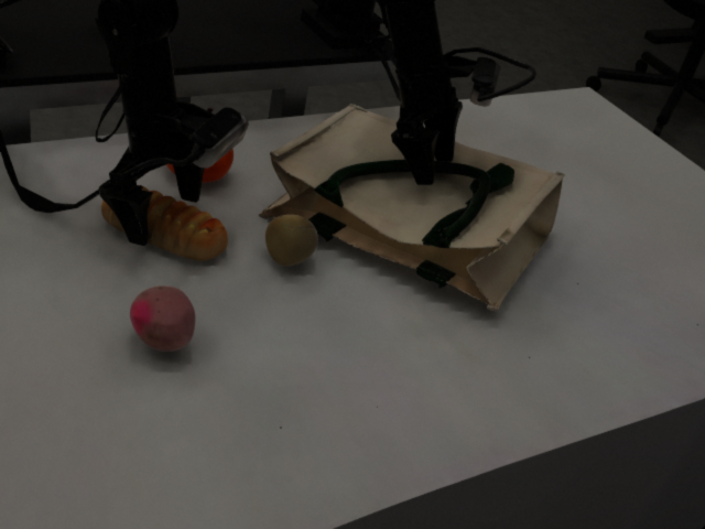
Which of the brown potato near column 295, row 244 and the point at column 261, row 96 is at the front, depth-wise? -> the brown potato near column 295, row 244
Would the beige bag near column 442, row 224 be more than 200 centimetres from the camera in this shot? Return a boolean. -> false
From this vantage point, how far off is the point at column 311, row 97? Write numbers in words. -> three hundred one centimetres
